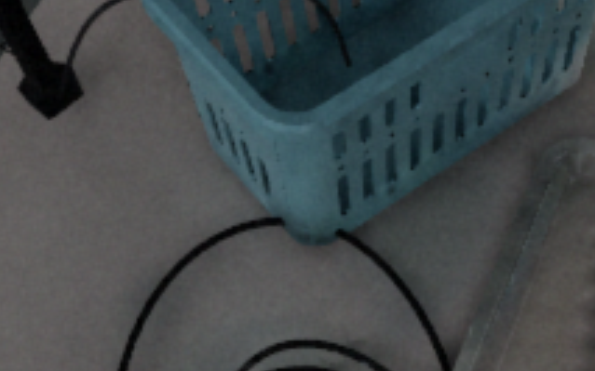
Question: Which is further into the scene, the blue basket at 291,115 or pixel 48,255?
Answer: Pixel 48,255

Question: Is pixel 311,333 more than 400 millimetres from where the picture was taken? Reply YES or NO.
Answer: YES

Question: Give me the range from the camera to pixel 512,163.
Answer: 982 millimetres

